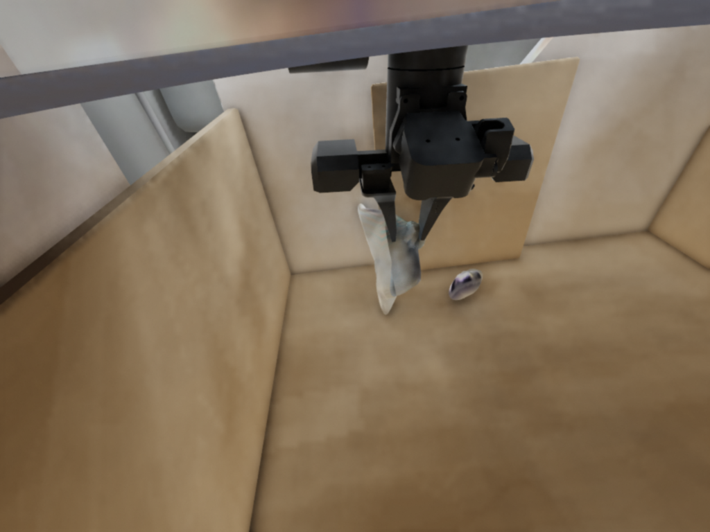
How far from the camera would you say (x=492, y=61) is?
1.113 ft

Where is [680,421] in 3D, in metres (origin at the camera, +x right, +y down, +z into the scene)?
(0.268, 0.128, 0.245)

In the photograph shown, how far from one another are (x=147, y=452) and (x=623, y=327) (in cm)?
42.3

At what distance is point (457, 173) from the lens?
193 millimetres

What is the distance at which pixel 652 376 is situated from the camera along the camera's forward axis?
27.5cm

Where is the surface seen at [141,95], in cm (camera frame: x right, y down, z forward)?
(-22.9, -18.3, 31.8)

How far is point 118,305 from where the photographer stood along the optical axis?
12.7cm

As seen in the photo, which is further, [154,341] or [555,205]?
[555,205]

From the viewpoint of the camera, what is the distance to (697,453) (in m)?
0.227

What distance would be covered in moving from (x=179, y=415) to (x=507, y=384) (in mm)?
272

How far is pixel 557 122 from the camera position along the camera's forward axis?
1.011 ft

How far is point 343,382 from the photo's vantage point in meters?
0.303

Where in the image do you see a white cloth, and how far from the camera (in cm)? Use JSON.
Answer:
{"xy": [396, 273], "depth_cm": 30.7}

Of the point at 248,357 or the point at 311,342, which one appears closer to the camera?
the point at 248,357

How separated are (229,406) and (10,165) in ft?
0.574

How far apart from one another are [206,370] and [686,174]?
1.900ft

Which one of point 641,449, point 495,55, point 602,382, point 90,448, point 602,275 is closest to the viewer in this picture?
point 90,448

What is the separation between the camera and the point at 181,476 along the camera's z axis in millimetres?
153
